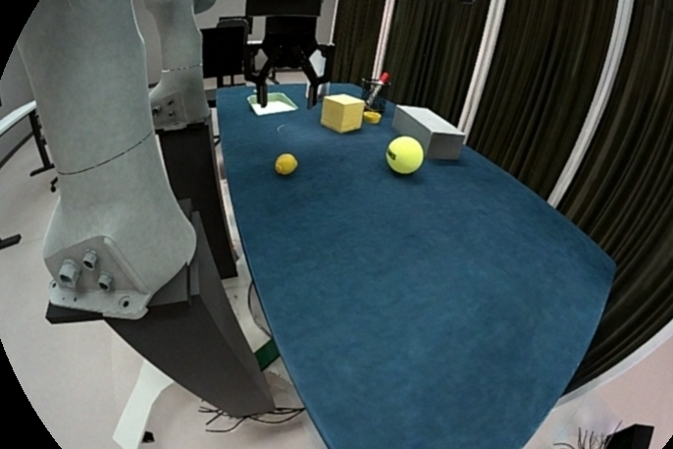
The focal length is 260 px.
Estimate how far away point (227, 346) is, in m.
0.304
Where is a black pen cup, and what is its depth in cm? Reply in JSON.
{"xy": [381, 111], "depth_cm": 77.6}
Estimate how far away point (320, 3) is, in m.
0.237
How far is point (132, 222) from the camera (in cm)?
16.8
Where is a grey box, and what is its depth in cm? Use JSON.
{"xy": [414, 123], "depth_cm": 57.7}
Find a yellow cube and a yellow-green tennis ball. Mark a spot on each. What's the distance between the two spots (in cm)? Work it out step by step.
Yellow cube: at (343, 111), depth ≈ 56.6 cm
Yellow-green tennis ball: at (409, 154), depth ≈ 43.9 cm
Offset in the image plane ≈ 17.5 cm
Depth offset = 56.6 − 43.9 = 12.7 cm
Straight-line distance = √(offset in the image plane² + depth offset²) = √(17.5² + 12.7²) = 21.6 cm
